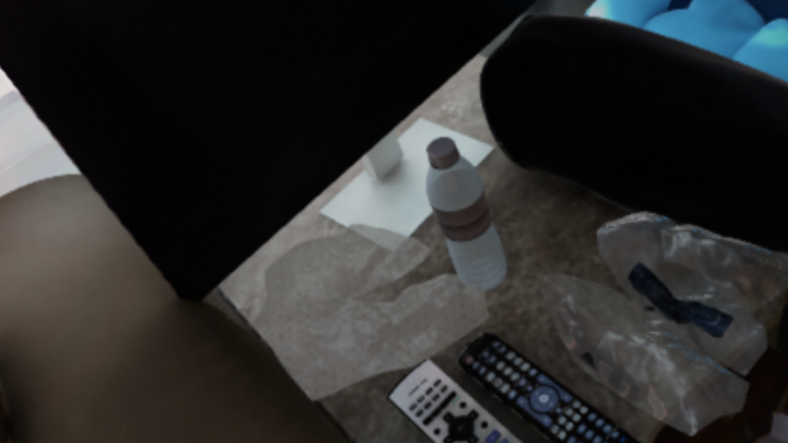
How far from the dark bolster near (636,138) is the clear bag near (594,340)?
about 0.206 m
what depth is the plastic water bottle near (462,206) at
about 0.702 m
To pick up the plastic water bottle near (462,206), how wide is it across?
about 0.051 m
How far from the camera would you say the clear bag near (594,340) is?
about 0.704 m
